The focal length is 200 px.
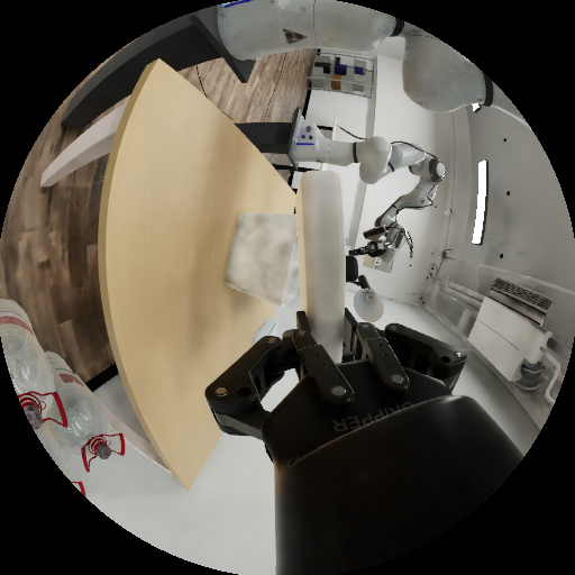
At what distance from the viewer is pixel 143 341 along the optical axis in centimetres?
23.4

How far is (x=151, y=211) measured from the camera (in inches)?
7.97

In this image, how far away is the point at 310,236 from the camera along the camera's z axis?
131 mm

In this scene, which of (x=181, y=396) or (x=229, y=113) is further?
(x=229, y=113)

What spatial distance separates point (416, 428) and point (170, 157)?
321 millimetres

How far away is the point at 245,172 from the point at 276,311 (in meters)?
1.733

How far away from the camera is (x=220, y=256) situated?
1.389 ft

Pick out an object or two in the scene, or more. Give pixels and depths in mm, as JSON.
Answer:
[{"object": "rectangular bin", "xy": [264, 240], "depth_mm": 437}]

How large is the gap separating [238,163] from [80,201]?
2.528 feet

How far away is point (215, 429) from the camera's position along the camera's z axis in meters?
0.571

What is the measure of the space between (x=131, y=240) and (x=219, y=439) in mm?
835

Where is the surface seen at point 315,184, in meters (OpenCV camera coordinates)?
(0.018, -0.068, 0.121)

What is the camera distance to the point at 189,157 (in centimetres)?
23.1

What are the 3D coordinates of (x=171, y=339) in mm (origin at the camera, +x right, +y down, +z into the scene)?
(-204, 91, 303)

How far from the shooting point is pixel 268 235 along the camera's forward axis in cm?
43.4

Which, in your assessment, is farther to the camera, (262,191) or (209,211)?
(262,191)

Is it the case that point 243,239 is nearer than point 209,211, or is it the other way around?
point 209,211

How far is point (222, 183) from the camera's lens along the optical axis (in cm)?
34.5
